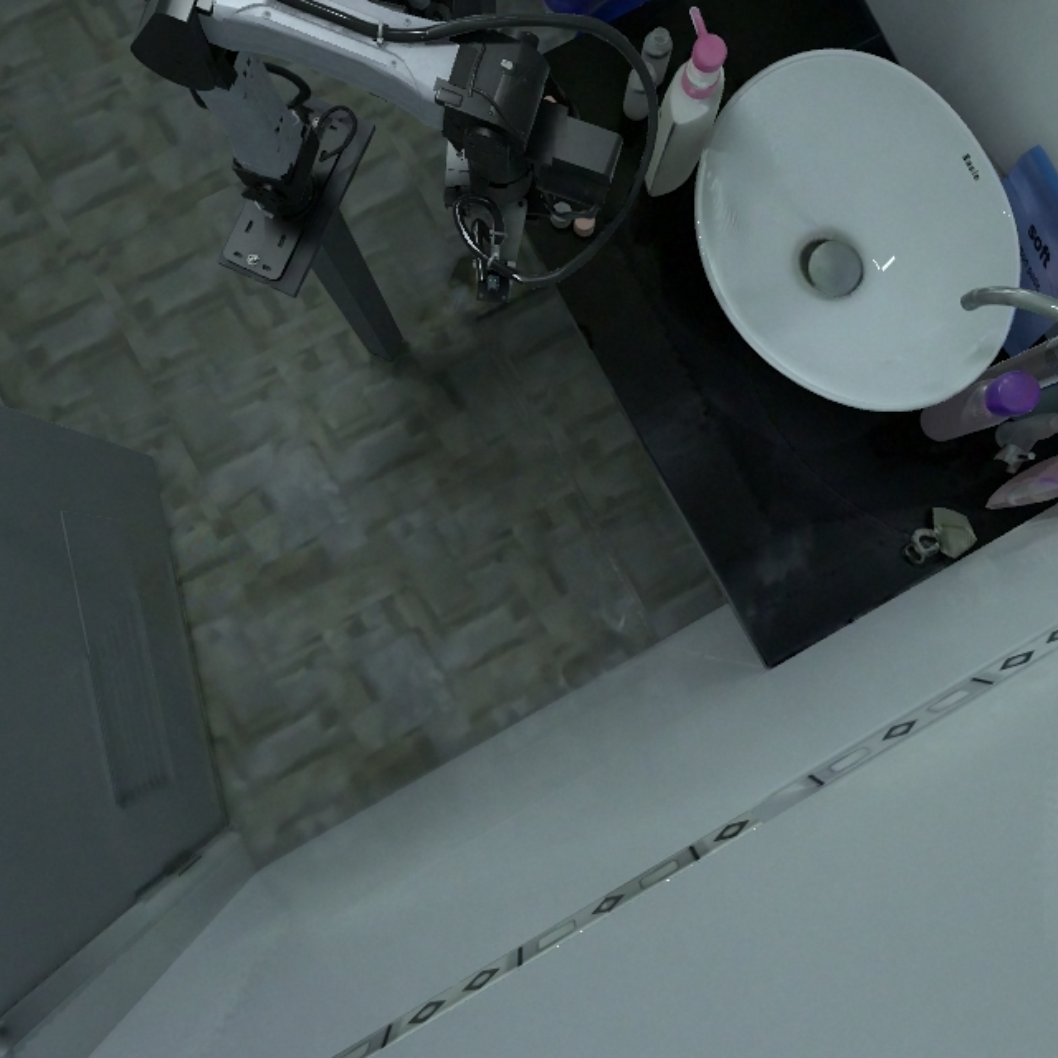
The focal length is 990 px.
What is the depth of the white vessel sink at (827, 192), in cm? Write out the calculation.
True size ≈ 40.2 cm
Edges: (751, 77), (960, 391)
Apparent size = √((960 - 751)² + (391 - 77)²) = 377 px
Depth = focal length · true size / apparent size = 990 · 40.2 / 377 = 105.6 cm
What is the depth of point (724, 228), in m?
1.12
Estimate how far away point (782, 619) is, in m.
1.17
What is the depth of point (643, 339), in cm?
117.2
